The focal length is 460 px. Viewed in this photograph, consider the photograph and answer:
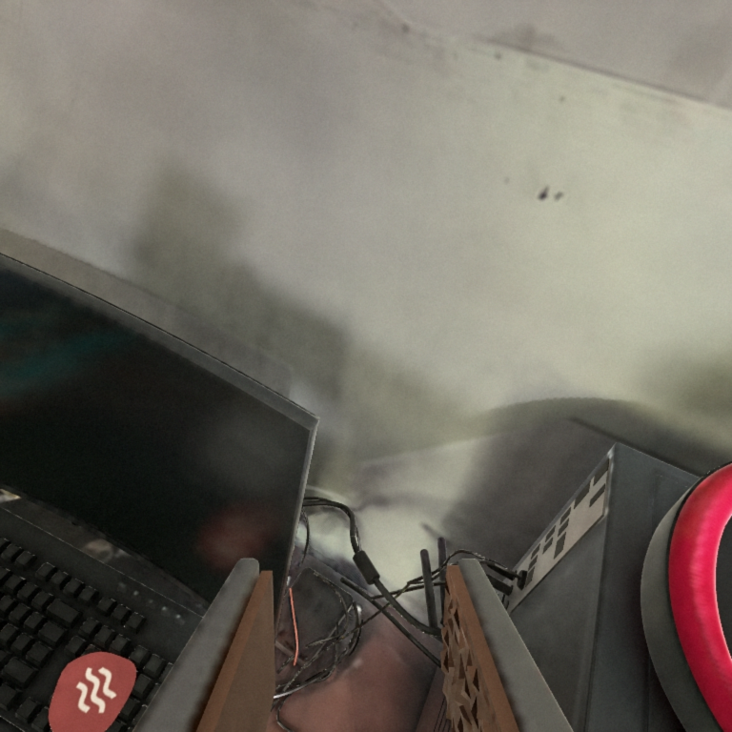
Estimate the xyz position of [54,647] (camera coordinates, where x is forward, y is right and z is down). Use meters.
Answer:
(0.474, -0.322, 0.292)

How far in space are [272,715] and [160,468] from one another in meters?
0.32

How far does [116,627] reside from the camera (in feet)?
1.61

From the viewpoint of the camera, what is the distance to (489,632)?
6.5cm

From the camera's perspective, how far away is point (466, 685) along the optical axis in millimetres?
65

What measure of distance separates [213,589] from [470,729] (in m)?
0.45

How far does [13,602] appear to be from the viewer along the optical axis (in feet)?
1.61

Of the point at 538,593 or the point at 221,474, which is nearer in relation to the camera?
the point at 538,593

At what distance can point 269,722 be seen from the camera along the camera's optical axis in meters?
0.48

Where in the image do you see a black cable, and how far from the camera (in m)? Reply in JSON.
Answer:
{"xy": [374, 575], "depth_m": 0.395}

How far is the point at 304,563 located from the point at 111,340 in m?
0.42

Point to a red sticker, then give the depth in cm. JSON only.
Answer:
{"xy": [98, 678], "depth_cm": 45.6}

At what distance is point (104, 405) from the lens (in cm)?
35.6

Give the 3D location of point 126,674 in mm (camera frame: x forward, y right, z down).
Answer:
(460, -241, 310)

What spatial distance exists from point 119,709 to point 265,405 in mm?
398

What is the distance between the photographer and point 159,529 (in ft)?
1.43

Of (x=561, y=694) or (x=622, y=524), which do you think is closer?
(x=561, y=694)

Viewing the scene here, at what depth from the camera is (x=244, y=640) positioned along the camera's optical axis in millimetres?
66

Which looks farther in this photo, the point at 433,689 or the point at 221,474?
the point at 433,689
